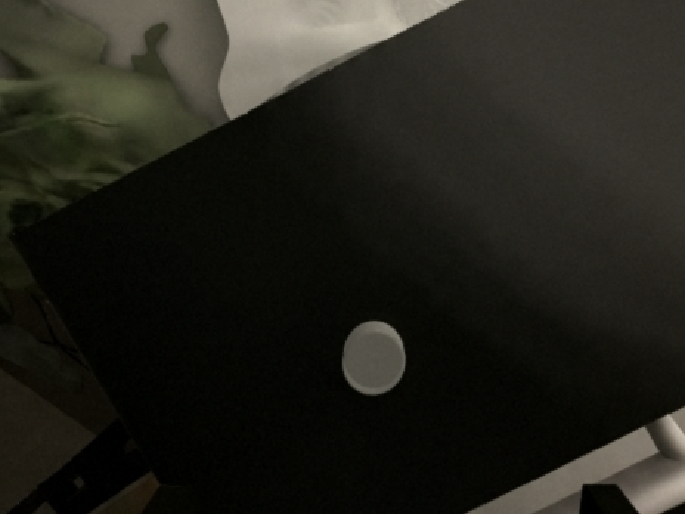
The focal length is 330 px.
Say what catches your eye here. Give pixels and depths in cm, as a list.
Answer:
- white bottle lid (384, 347): 13.5 cm

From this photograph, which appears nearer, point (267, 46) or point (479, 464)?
point (479, 464)

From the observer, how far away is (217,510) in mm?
161

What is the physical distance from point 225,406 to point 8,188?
31.5 cm

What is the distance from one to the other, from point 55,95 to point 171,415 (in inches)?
11.33

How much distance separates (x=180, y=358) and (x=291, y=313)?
0.051 metres

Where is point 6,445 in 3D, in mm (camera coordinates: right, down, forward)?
(-1128, 632, 1297)

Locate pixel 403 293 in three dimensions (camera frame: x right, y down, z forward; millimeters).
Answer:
(27, 15, 139)

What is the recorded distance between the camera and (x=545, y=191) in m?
0.128

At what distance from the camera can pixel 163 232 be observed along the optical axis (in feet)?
0.474

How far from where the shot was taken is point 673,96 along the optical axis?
0.118 meters

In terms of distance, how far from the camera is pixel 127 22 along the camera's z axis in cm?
33.4

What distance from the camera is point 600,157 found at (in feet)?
0.407

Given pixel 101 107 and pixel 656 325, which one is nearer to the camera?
pixel 656 325

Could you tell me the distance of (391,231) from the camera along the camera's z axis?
0.136 meters

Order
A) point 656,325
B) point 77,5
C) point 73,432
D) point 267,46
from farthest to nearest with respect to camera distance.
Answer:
1. point 73,432
2. point 77,5
3. point 267,46
4. point 656,325

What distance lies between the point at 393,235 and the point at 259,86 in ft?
0.781

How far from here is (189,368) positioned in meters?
0.152
